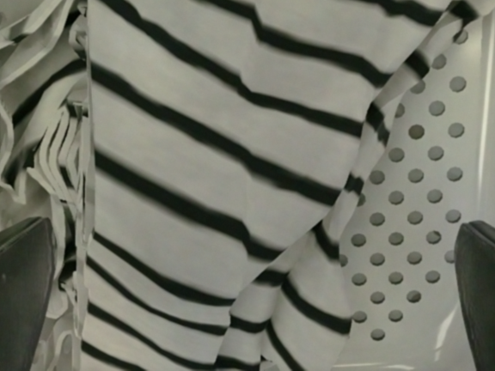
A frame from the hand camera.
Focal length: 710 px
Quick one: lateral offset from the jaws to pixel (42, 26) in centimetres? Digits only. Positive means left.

+6.6

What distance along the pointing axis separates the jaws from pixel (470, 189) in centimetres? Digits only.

7.9

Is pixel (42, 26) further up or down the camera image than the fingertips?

up

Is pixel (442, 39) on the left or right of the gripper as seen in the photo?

right

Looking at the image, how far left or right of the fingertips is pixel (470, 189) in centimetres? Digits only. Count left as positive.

-7.9

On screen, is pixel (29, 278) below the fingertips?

yes

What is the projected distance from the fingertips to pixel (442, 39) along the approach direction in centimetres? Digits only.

8.8

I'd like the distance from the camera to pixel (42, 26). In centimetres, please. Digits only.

21.6

